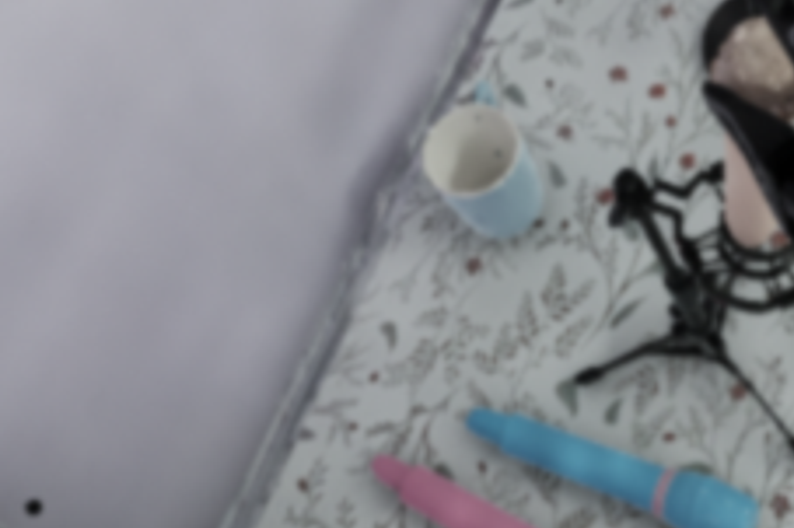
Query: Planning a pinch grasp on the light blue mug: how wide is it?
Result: 12.1 centimetres
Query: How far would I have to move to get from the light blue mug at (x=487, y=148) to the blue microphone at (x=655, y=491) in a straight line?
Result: 32.2 centimetres
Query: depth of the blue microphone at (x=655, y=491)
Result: 106.3 centimetres
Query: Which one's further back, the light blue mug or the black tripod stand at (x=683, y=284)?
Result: the light blue mug
